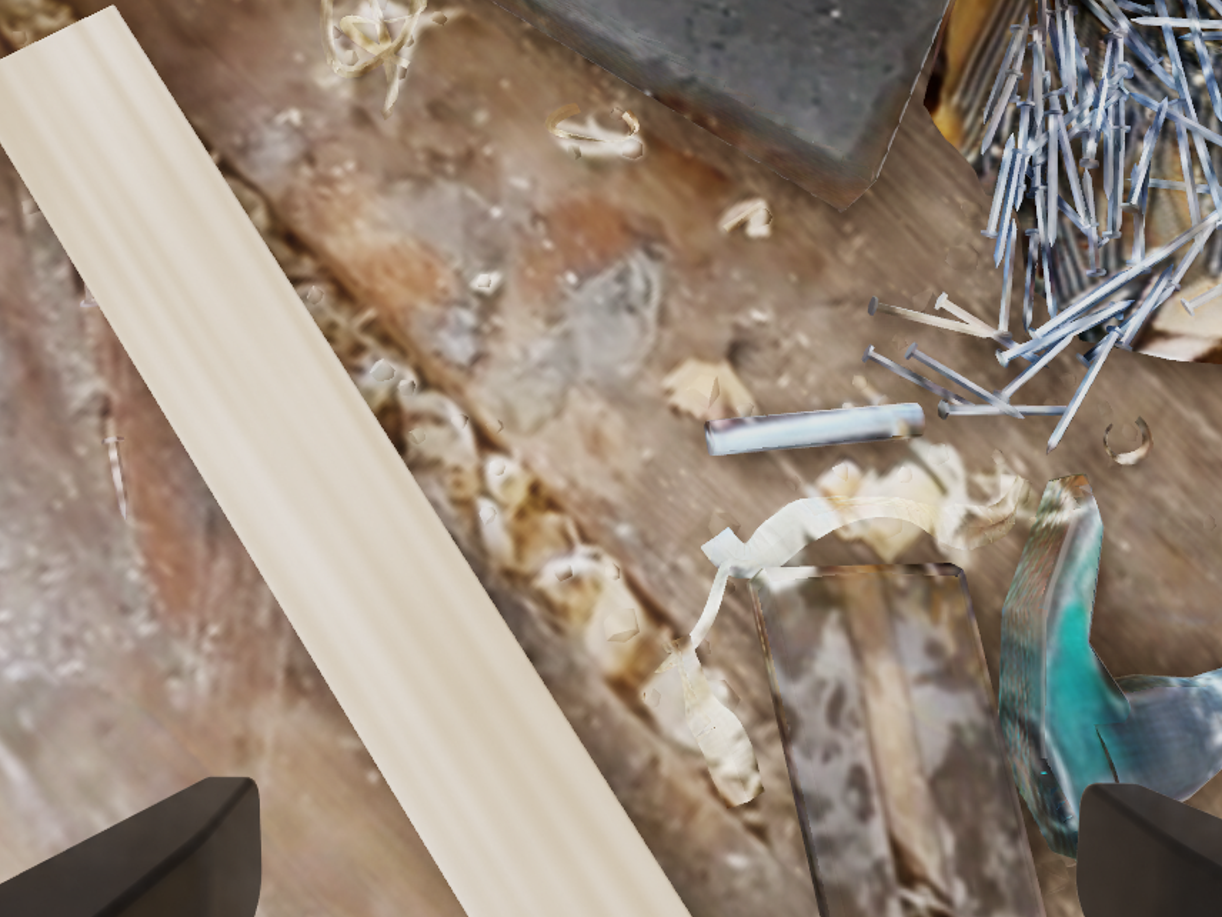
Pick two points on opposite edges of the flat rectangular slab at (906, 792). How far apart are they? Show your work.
True span ≈ 4.6 cm
Edge pixels: (798, 817), (1011, 769)
Span in pixels = √((1011 − 798)² + (817 − 769)²) = 218 px
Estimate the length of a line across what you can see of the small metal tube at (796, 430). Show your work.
True span ≈ 4.9 cm
Edge pixels: (705, 438), (925, 419)
Span in pixels = √((925 − 705)² + (438 − 419)²) = 221 px
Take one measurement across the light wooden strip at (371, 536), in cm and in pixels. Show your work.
True span ≈ 3.4 cm
Edge pixels: (275, 598), (428, 501)
Span in pixels = √((428 − 275)² + (598 − 501)²) = 181 px
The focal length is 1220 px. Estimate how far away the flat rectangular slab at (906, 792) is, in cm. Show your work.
Depth = focal length × true span / span in pixels = 1220 × 4.6 / 218 = 25.7 cm
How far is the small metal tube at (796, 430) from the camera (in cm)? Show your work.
Depth = focal length × true span / span in pixels = 1220 × 4.9 / 221 = 27.0 cm
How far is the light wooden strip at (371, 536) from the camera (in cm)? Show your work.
Depth = focal length × true span / span in pixels = 1220 × 3.4 / 181 = 22.9 cm
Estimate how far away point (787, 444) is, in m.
0.264
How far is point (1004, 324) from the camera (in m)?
0.276
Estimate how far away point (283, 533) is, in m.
0.233
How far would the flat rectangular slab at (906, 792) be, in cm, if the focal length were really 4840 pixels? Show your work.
Depth = focal length × true span / span in pixels = 4840 × 4.6 / 218 = 102.1 cm
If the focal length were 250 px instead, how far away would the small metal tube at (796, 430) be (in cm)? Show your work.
Depth = focal length × true span / span in pixels = 250 × 4.9 / 221 = 5.5 cm
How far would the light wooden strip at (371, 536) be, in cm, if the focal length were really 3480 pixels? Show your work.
Depth = focal length × true span / span in pixels = 3480 × 3.4 / 181 = 65.4 cm
